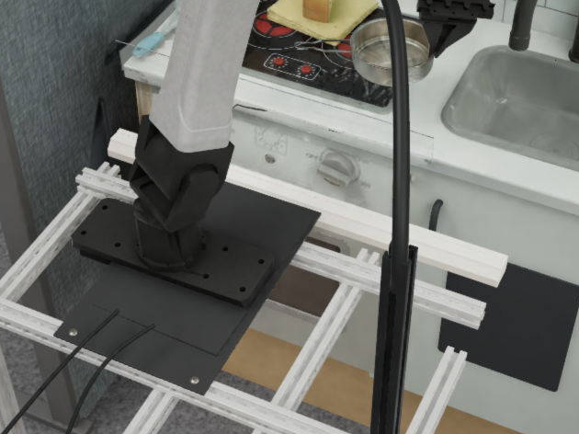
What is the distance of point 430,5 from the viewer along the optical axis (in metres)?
1.17

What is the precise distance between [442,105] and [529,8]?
0.506 feet

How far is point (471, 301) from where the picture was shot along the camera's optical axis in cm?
110.6

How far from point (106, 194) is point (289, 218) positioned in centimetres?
20.8

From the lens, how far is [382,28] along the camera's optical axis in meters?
1.29

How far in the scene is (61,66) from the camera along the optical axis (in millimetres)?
1404

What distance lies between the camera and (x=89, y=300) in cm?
110.8

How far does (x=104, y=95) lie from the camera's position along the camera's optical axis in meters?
1.52

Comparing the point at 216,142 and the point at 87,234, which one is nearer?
the point at 216,142

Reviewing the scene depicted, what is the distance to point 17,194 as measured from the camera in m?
1.40

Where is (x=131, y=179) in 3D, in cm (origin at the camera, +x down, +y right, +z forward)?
(-3.6, -15.2, 109.7)

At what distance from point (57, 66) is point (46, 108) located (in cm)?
5.3

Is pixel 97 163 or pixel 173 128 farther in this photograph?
pixel 97 163

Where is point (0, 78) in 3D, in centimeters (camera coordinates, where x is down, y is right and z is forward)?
(-15.7, -32.8, 129.2)

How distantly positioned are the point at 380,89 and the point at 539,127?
0.689 ft

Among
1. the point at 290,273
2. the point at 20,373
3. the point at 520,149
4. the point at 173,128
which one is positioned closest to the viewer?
the point at 173,128

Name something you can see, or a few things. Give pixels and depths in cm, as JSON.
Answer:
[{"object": "cheese", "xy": [313, 6], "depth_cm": 140.7}, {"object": "silver metal pot", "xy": [377, 49], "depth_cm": 129.3}, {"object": "oven knob", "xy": [330, 170], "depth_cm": 132.7}, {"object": "tap spout", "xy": [521, 31], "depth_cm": 125.7}]

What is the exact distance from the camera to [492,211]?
50.42 inches
